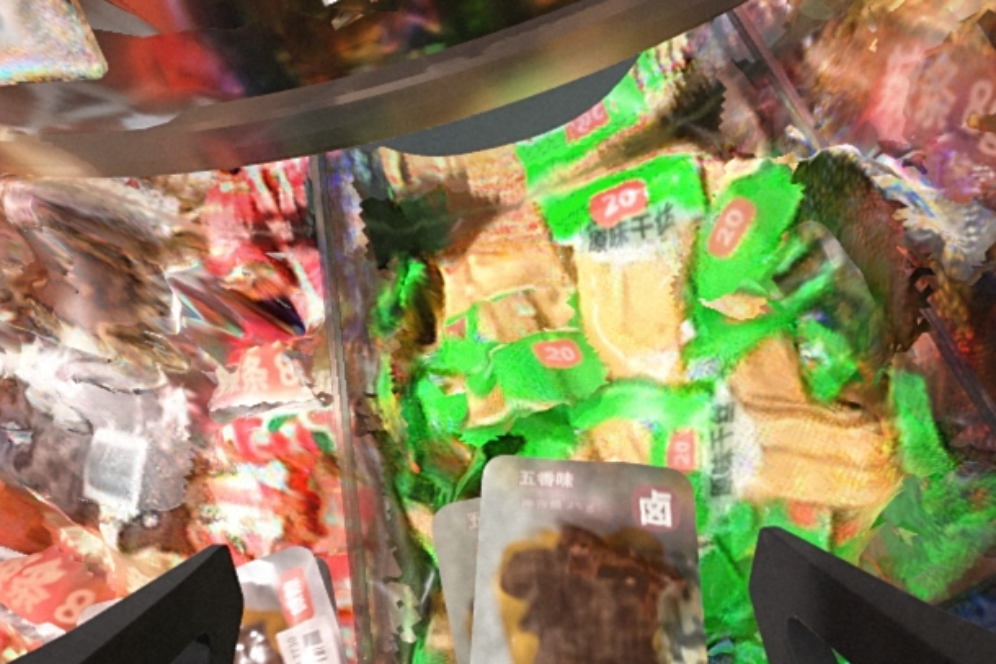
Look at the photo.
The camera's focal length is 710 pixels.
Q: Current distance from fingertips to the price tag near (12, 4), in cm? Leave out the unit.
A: 14.8
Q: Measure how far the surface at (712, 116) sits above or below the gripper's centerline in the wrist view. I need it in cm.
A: up by 4.3
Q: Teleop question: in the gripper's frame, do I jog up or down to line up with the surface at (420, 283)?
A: down
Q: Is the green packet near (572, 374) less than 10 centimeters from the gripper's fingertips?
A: No.
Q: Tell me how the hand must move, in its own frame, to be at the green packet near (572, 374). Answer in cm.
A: right by 3.8, down by 5.1, forward by 17.3
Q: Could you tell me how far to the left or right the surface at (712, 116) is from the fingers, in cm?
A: right by 9.4
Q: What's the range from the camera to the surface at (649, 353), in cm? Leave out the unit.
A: 29.5
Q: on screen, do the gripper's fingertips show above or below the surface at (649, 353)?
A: Below.
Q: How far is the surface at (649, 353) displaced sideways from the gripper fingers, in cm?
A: right by 7.0
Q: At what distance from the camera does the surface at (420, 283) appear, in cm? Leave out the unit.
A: 30.9
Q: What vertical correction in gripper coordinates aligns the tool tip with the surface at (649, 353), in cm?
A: down by 4.4
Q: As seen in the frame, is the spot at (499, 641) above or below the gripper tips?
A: Below.
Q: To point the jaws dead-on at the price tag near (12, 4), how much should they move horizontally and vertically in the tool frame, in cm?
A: left by 9.7, up by 8.2
